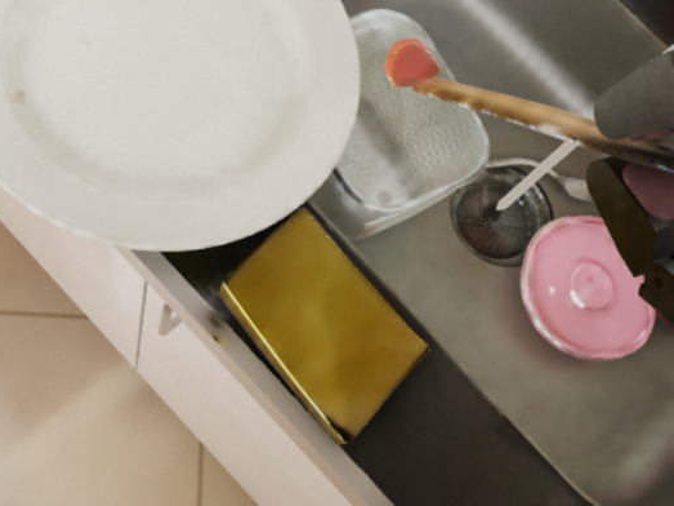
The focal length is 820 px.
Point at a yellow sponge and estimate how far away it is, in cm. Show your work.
Location: (317, 354)
Edge pixels: (254, 249), (386, 398)
Span in pixels = sqrt((386 - 254)**2 + (398 - 249)**2) = 199 px
True span ~ 11.7 cm
Distance from the camera = focal length * true span / span in pixels = 820 * 11.7 / 199 = 48.2 cm
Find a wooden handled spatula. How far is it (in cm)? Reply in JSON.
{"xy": [413, 54], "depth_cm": 50.5}
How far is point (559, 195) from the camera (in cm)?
68.9
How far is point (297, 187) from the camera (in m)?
0.49
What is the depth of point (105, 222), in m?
0.47
